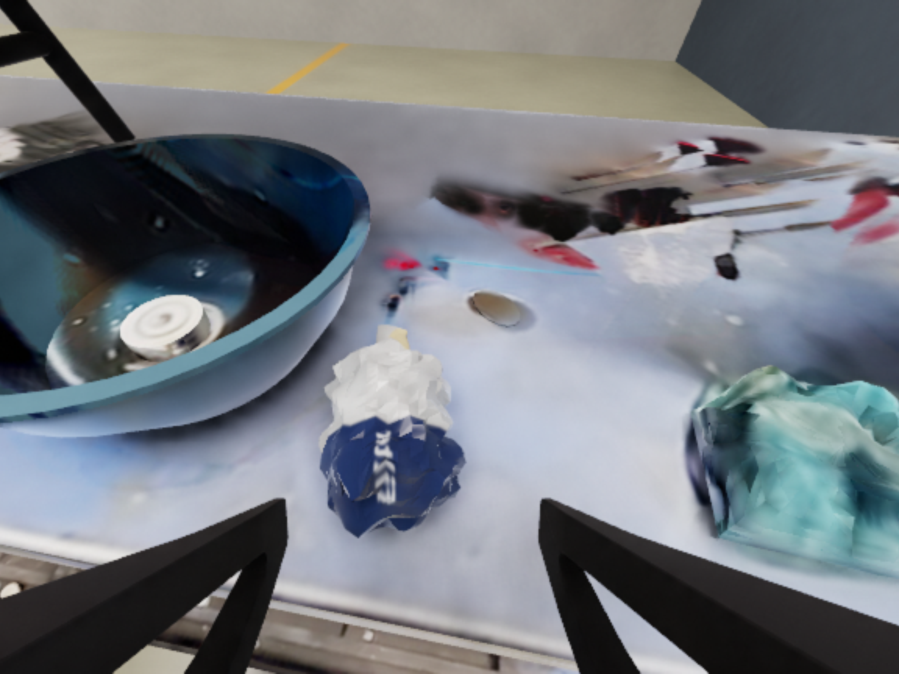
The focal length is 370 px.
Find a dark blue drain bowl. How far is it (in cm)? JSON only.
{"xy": [7, 300], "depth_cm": 20.2}
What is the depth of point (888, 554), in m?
0.134
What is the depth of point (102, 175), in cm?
23.9
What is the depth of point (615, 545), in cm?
6.7
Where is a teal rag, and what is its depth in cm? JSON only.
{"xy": [888, 484], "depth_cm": 14.9}
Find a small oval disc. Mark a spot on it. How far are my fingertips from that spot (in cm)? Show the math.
Where the fingertips would meet: pixel (413, 519), depth ≈ 10.6 cm
Small oval disc: pixel (500, 311), depth ≈ 24.6 cm
Ahead = object depth − fingertip depth = 24.6 − 10.6 = 14.0 cm
Right of the fingertips ≈ 5.8 cm
Down from the fingertips ≈ -7.0 cm
Straight-line distance = √(ahead² + right² + down²) = √(14.0² + 5.8² + (-7.0)²) = 16.7 cm
